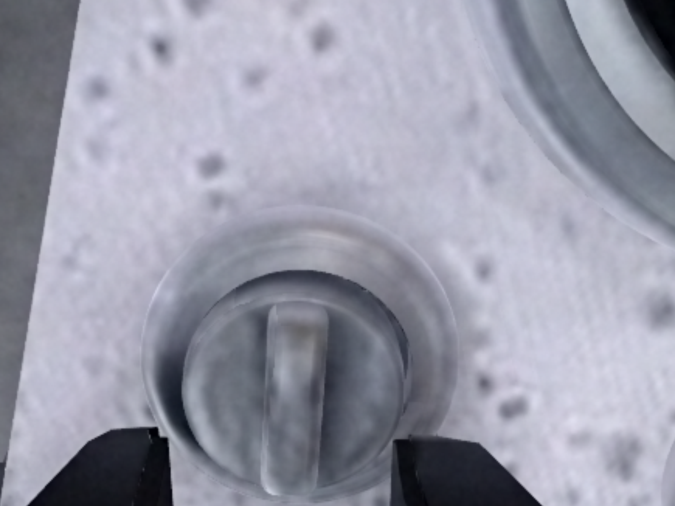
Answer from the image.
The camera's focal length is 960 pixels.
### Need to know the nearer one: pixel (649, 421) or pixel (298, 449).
Pixel (298, 449).

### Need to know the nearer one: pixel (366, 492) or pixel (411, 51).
Pixel (411, 51).

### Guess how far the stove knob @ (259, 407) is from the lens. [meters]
0.151 metres.

